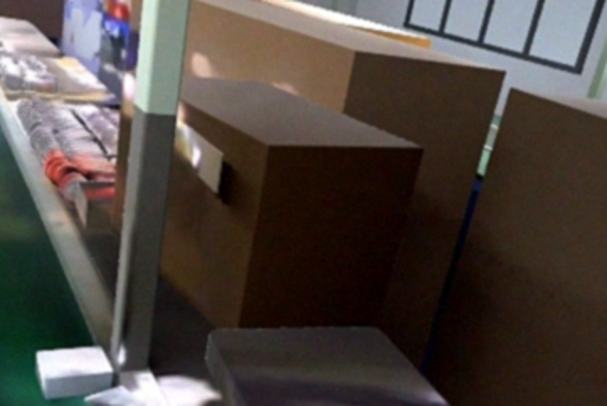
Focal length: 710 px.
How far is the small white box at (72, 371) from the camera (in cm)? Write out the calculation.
True size ≈ 10.4 cm
Opposite edges: (37, 375), (112, 367)
Size in the image = √((112 - 37)² + (375 - 367)²) = 75 px
Depth = focal length · true size / size in the image = 710 · 10.4 / 75 = 98.5 cm
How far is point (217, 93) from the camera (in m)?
1.396
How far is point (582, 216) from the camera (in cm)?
152.6
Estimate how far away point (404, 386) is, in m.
1.106
